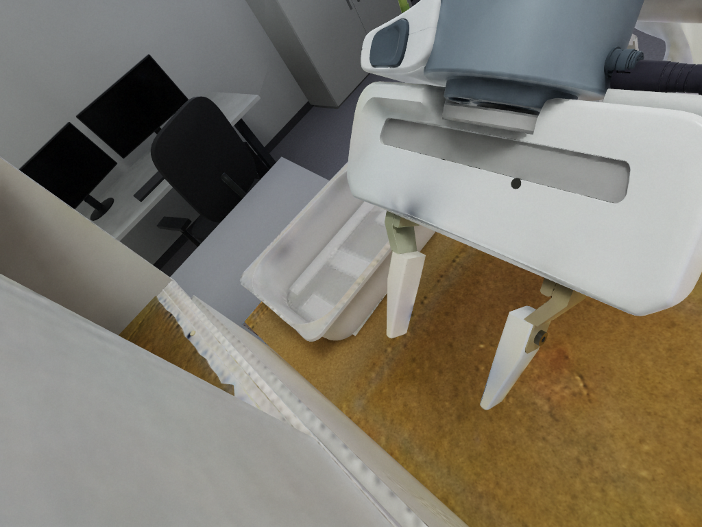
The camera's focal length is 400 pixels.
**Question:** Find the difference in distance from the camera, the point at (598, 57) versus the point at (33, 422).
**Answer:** 3.4 centimetres

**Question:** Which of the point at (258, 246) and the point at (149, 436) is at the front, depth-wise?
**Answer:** the point at (149, 436)

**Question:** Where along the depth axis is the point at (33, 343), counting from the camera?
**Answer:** 16.8 centimetres

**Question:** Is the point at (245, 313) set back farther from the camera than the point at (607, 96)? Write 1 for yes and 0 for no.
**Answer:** 1

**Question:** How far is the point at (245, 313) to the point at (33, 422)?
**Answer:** 118.2 centimetres

